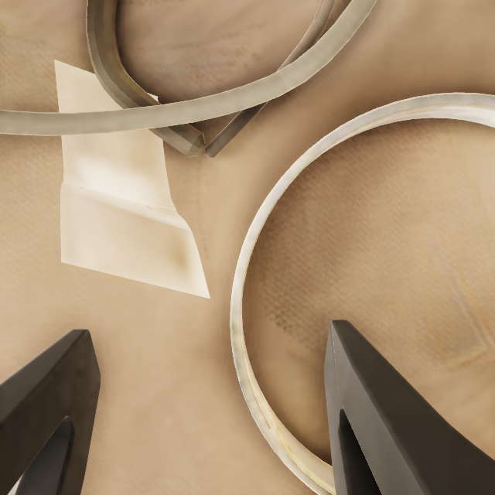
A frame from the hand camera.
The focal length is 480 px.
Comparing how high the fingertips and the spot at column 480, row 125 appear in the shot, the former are lower.
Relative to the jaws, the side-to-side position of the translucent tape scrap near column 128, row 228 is 1.8 cm left.
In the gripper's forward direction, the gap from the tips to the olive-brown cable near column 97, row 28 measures 4.0 cm.
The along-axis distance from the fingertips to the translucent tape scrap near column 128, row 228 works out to 2.2 cm.
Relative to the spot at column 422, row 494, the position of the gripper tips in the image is higher.
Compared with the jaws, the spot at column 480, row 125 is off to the right.
